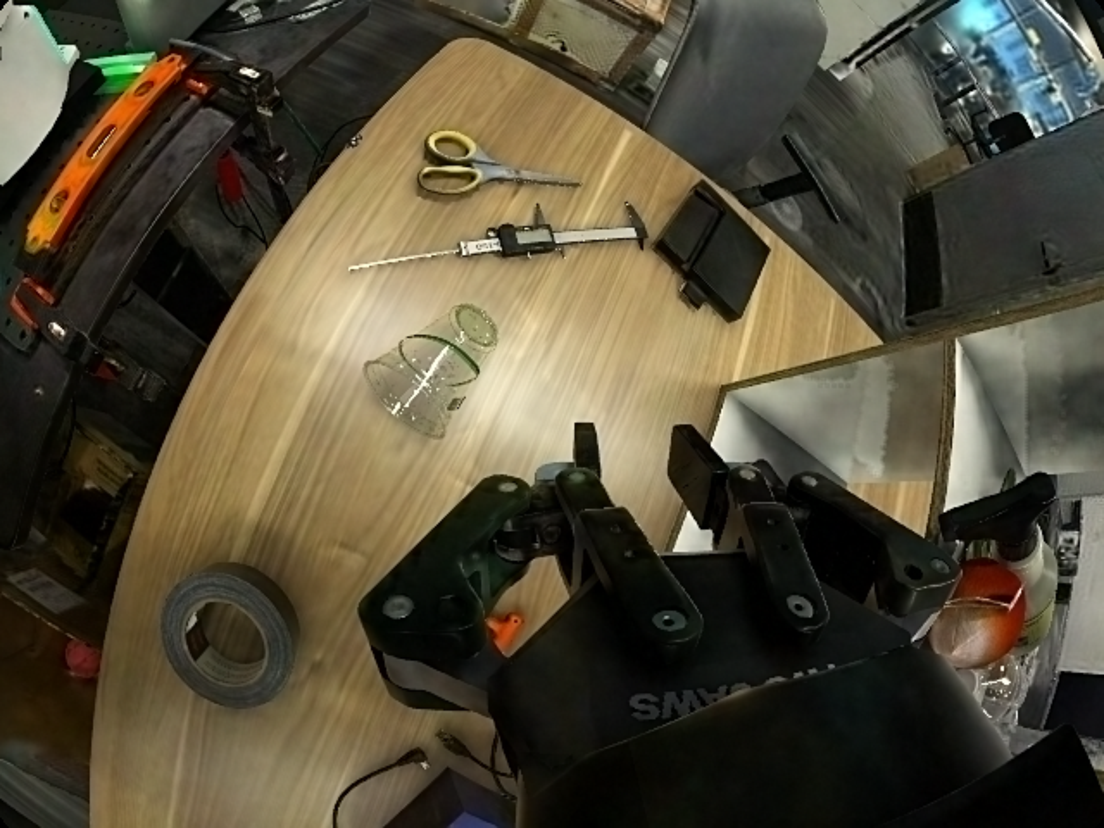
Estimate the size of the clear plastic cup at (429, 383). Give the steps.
Actual span: about 12.1 cm
Opposite edges: (387, 410), (498, 341)
Apparent span = sqrt((498 - 387)^2 + (410 - 341)^2) = 131 px
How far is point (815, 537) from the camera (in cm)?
12.6
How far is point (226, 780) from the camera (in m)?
0.30
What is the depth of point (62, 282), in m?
0.20
